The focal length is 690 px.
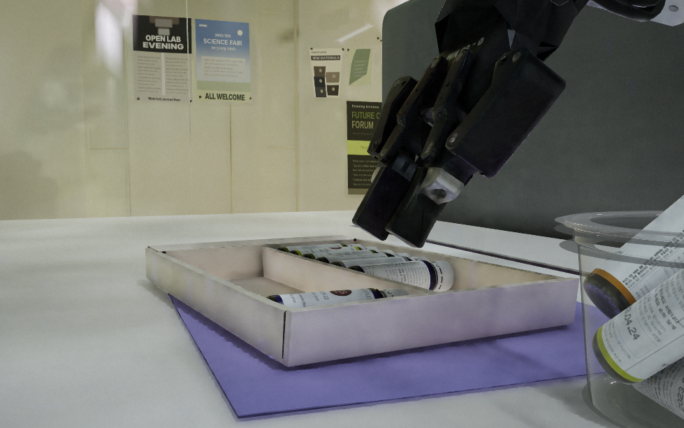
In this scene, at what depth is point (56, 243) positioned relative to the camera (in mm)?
828

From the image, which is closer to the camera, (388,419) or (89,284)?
(388,419)

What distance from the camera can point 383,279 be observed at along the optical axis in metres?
0.401

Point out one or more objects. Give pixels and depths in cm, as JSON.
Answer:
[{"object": "wooden tray", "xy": [244, 282], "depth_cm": 54.1}]

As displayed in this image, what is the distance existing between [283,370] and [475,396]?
0.086m

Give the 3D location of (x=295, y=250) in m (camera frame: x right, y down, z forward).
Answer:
(-0.037, 0.029, 0.537)

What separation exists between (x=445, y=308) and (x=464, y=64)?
12.5cm

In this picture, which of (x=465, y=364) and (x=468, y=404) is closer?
(x=468, y=404)

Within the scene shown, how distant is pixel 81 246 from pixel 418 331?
57.3 cm

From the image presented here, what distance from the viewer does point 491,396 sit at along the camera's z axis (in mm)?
281

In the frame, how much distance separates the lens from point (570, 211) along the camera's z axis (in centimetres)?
89.4

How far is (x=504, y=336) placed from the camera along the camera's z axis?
14.70 inches

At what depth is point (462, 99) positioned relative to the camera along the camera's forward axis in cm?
35.8

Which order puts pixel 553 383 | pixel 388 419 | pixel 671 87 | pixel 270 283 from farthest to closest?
1. pixel 671 87
2. pixel 270 283
3. pixel 553 383
4. pixel 388 419

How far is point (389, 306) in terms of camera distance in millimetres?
329

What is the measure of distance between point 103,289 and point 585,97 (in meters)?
0.627

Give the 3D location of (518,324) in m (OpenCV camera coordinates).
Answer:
(0.095, 0.060, 0.371)

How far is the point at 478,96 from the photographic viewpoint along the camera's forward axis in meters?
0.353
